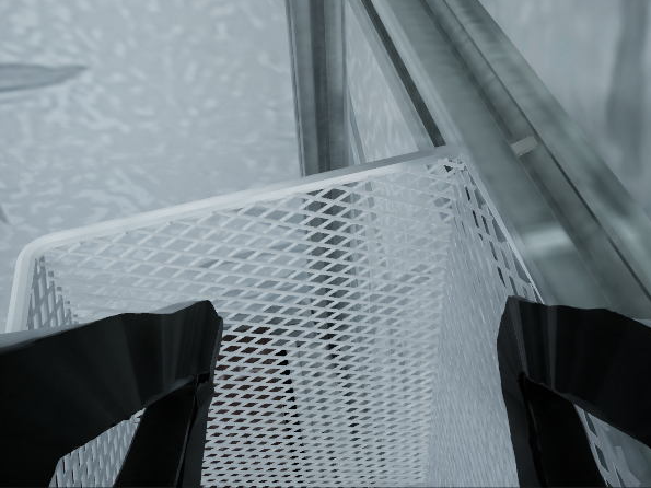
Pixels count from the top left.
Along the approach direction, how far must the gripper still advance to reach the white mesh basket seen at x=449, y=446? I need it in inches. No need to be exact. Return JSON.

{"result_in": 4}

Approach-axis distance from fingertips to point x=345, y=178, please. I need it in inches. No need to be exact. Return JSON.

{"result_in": 2}

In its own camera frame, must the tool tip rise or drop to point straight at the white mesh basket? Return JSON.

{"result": "down"}

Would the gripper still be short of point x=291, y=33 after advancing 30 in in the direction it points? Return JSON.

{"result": false}

